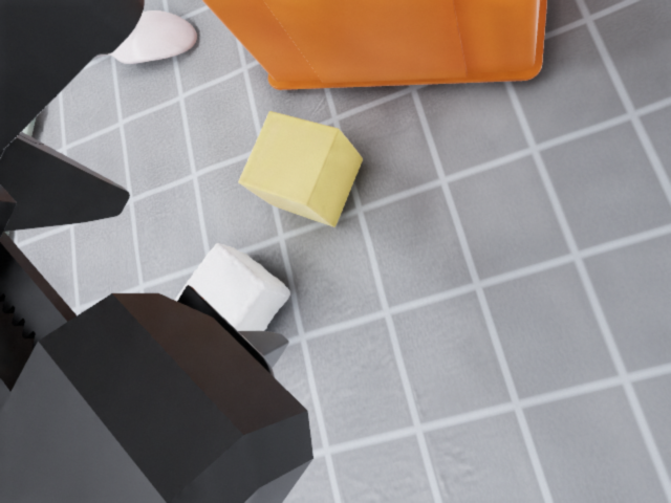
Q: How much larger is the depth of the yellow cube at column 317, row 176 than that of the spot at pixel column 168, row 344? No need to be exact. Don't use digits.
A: five inches
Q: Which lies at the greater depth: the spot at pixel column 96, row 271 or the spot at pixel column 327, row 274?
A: the spot at pixel column 96, row 271
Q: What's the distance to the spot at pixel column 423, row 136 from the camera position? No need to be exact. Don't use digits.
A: ten inches
